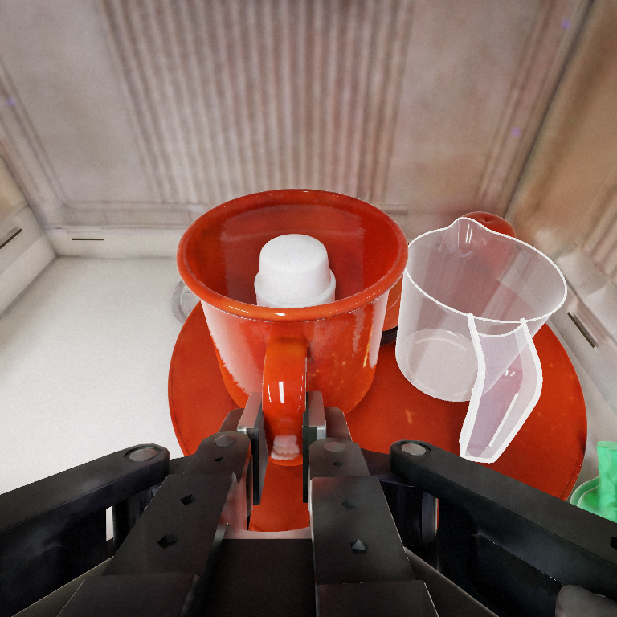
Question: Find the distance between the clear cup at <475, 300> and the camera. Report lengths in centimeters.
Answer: 25.0

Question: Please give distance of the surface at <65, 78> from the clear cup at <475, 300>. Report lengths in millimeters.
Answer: 345

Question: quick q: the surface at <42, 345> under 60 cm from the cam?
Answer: Yes.

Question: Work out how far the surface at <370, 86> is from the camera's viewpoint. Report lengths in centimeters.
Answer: 27.4

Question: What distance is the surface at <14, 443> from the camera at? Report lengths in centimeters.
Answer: 22.6

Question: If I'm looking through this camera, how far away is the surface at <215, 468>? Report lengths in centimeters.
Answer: 7.6

